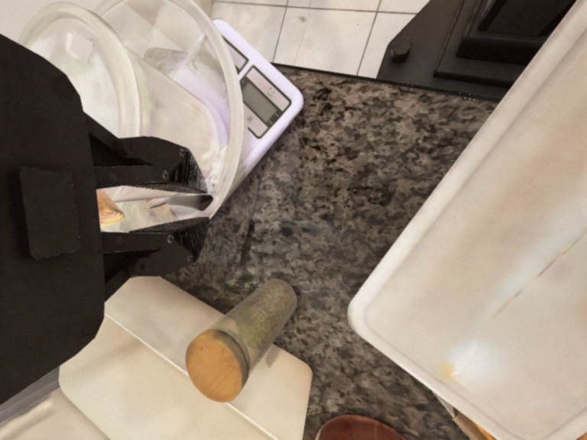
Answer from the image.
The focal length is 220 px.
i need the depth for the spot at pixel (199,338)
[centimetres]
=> 17
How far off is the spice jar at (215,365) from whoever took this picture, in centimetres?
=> 17
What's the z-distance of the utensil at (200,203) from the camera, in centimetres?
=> 17
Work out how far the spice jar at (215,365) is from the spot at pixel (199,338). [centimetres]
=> 2
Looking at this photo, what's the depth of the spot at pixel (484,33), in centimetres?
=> 55
